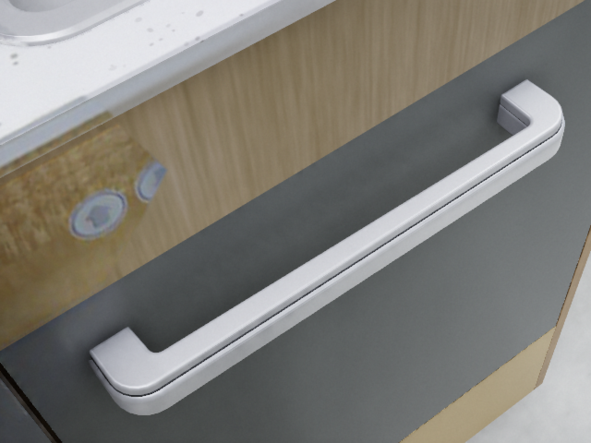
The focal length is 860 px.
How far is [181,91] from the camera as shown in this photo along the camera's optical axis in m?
0.28

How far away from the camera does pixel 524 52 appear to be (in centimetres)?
39.0

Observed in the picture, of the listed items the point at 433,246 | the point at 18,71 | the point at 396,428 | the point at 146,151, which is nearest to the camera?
the point at 18,71

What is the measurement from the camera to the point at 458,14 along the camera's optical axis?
338 mm

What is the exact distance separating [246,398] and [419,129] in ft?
0.57

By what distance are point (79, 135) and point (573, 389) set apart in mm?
684

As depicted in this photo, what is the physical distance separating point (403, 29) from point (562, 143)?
0.643ft

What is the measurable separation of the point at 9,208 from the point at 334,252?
0.461 feet

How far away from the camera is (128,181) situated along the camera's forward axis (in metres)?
0.29

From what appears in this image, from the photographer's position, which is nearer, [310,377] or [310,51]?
[310,51]

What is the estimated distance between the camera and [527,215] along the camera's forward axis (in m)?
0.52

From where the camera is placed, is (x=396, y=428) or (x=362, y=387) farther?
(x=396, y=428)

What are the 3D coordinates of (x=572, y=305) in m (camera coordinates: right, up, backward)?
(0.282, -0.086, -0.876)

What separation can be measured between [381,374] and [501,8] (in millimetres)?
273

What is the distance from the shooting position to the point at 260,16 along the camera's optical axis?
0.27m

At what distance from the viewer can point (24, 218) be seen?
27.0cm

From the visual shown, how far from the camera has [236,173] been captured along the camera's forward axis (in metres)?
0.32

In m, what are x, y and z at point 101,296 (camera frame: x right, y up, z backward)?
(-0.073, -0.028, -0.321)

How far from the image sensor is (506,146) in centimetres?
38.3

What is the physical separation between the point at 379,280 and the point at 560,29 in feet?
0.51

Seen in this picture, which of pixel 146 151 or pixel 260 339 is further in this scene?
pixel 260 339

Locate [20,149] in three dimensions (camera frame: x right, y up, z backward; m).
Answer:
(-0.078, 0.021, -0.244)

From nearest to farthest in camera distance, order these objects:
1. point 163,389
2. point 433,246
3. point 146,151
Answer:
point 146,151 < point 163,389 < point 433,246
